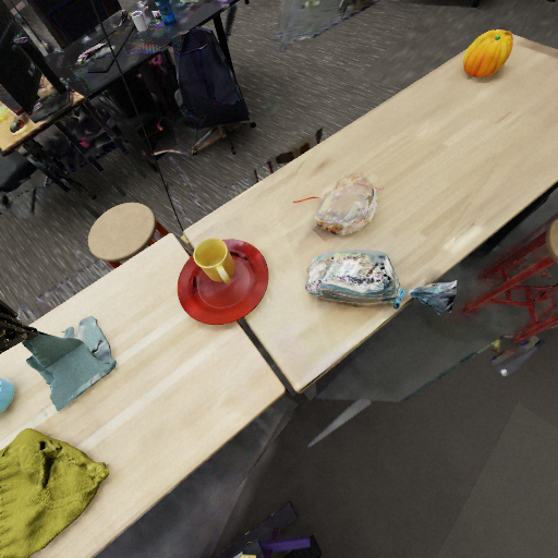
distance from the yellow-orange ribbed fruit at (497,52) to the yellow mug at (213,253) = 116.8 cm.
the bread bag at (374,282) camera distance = 61.2 cm.
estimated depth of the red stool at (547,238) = 103.7 cm.
